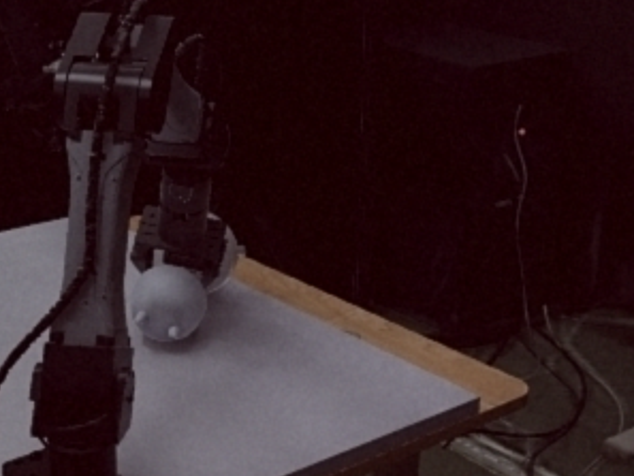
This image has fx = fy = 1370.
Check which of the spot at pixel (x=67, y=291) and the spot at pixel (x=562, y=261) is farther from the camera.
The spot at pixel (x=562, y=261).
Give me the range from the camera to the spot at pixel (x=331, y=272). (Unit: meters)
3.23 meters.
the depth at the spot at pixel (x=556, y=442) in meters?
2.62 meters.
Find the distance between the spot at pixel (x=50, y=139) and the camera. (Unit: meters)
1.70 meters.
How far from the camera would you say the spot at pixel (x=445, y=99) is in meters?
2.95 meters.
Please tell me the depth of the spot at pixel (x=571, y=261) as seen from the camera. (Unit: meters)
3.34 meters.
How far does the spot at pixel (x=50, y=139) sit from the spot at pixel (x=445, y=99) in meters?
1.40 meters.
